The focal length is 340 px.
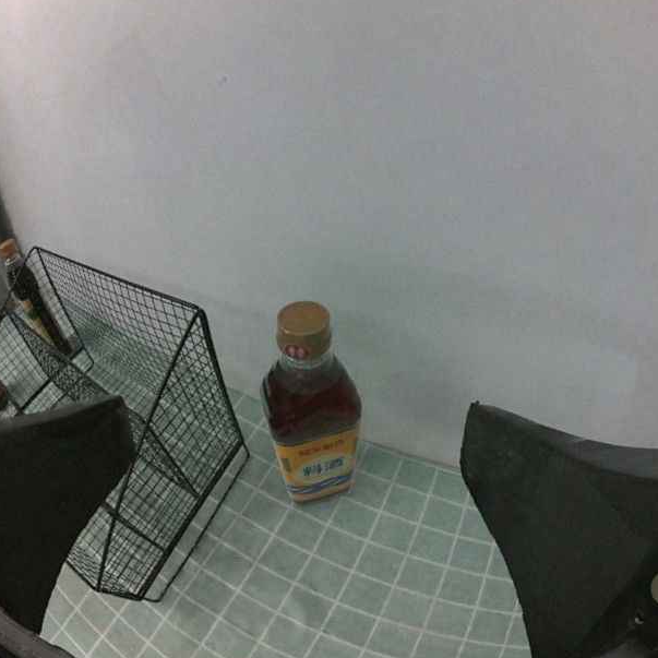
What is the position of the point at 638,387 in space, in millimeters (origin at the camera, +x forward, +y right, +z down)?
(209, 274, 60)

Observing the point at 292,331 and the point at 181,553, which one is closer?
the point at 292,331

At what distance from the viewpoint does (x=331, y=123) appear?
0.194 m

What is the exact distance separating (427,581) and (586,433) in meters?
0.225

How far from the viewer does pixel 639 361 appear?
0.641 ft

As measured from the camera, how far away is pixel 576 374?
0.232 meters

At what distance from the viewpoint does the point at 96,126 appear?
273 millimetres

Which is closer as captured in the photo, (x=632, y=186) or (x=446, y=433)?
(x=632, y=186)

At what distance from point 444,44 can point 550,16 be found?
0.067 m

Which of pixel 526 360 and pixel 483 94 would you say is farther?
pixel 526 360

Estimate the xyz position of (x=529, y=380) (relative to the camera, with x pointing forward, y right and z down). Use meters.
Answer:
(0.257, 0.174, 0.048)

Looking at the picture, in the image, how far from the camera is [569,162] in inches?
5.73

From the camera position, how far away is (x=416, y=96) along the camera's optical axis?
0.530ft

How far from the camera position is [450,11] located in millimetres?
118

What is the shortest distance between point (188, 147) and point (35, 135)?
0.390 m

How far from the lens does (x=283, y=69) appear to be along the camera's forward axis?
0.178m

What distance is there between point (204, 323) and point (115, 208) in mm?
241
